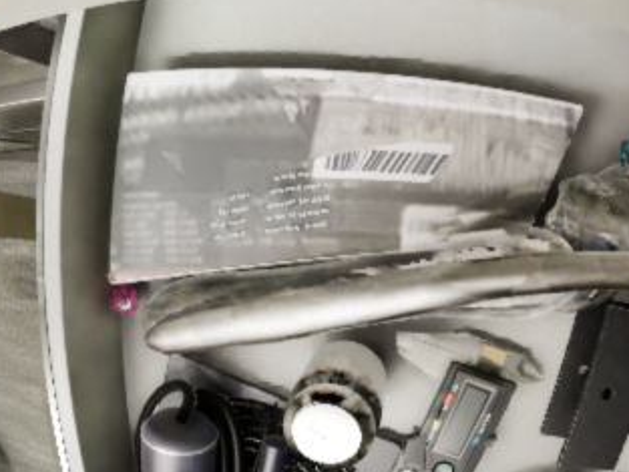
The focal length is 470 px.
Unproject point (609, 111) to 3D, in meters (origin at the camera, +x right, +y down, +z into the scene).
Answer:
(0.135, -0.065, 0.187)

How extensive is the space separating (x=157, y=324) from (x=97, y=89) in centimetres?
11.3

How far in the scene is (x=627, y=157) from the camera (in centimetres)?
17.5

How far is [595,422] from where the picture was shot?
6.50 inches

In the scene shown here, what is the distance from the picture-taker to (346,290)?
16.9 cm

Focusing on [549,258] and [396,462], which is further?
[396,462]

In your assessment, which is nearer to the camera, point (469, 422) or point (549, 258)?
point (549, 258)

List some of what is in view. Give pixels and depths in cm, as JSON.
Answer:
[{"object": "weight", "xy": [346, 424], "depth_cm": 15.7}, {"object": "bagged pack", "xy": [187, 183], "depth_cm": 19.9}, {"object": "black bracket", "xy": [623, 356], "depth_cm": 16.2}, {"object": "digital caliper", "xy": [473, 372], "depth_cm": 19.7}]

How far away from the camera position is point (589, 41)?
0.187 meters

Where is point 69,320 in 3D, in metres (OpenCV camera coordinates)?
(-0.113, 0.034, 0.194)

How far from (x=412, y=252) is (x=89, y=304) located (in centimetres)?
15.3

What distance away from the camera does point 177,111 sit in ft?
0.645

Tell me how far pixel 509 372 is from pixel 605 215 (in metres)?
0.085

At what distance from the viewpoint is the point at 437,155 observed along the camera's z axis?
0.179 meters

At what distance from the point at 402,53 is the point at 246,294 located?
12.8 centimetres

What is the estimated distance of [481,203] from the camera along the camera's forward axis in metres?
0.177

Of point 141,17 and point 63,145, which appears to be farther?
point 141,17

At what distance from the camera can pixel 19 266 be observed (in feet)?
3.870
